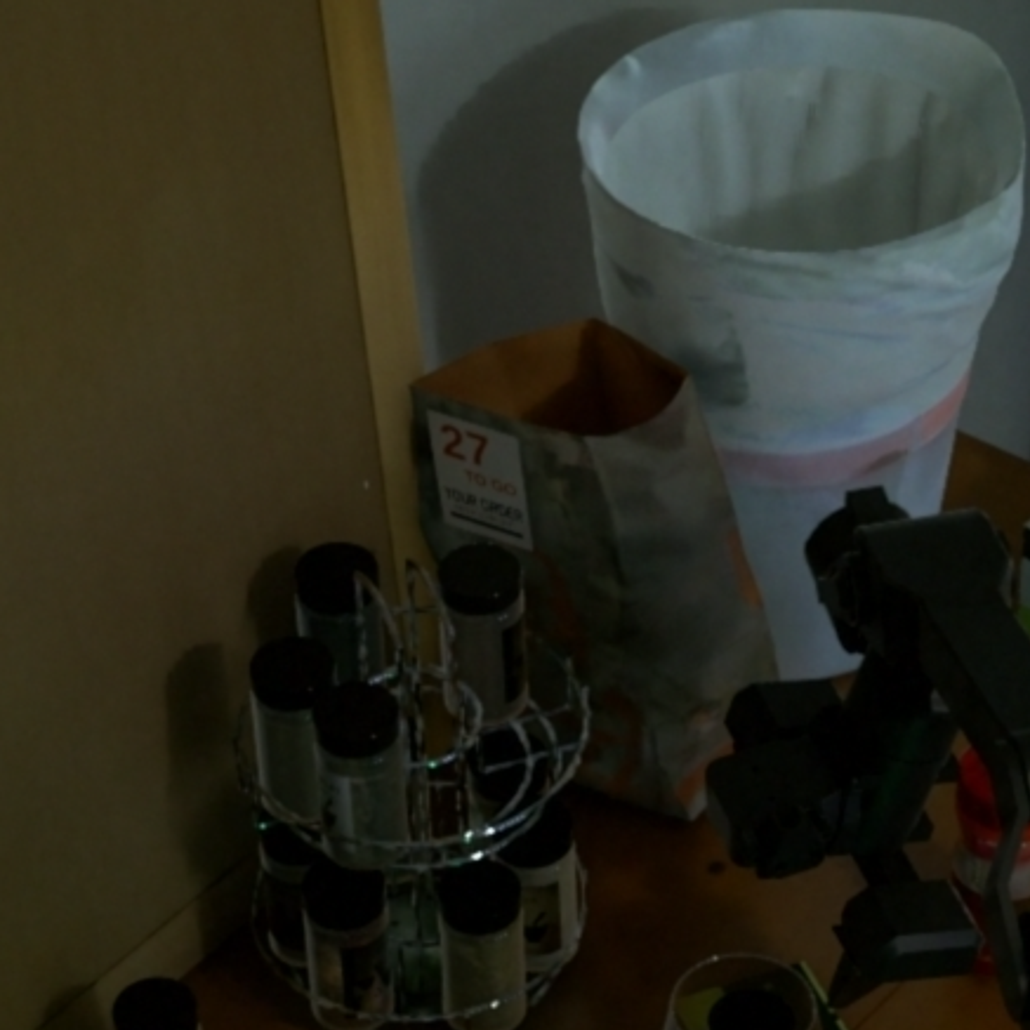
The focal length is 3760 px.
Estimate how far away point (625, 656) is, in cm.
200.0
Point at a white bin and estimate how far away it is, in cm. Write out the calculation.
Location: (880, 241)
Endpoints: (596, 261), (1022, 205)
Apparent span = √((1022 − 596)² + (261 − 205)²) = 430 px
Physical span ≈ 22.5 cm
Depth = focal length × physical span ÷ apparent span = 3760 × 22.5 ÷ 430 = 196.7 cm
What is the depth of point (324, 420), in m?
1.93
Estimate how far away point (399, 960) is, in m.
1.96
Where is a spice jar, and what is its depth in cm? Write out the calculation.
Location: (383, 814)
Endpoints: (318, 793), (405, 787)
Apparent span = √((405 − 318)² + (793 − 787)²) = 87 px
Physical span ≈ 4.2 cm
Depth = focal length × physical span ÷ apparent span = 3760 × 4.2 ÷ 87 = 181.5 cm
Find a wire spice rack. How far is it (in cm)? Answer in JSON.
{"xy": [411, 896], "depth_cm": 202.8}
